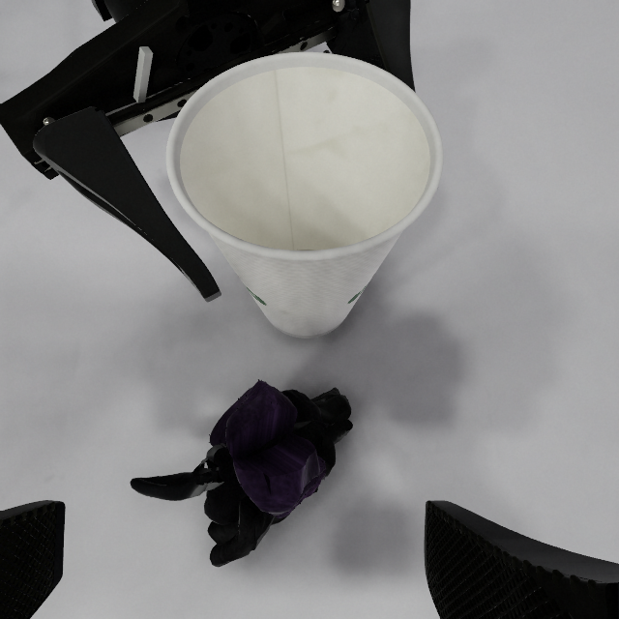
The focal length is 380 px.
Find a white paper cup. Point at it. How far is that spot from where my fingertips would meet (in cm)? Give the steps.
Where the fingertips would meet: pixel (246, 538), depth ≈ 10.7 cm
White paper cup: pixel (280, 201), depth ≈ 19.2 cm
Forward = object depth − fingertip depth = 19.2 − 10.7 = 8.5 cm
Right of the fingertips ≈ 0.3 cm
Down from the fingertips ≈ -12.0 cm
Distance = √(forward² + right² + down²) = √(8.5² + 0.3² + (-12.0)²) = 14.7 cm
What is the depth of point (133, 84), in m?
0.142
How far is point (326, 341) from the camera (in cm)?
21.7
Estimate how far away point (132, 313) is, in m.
0.222
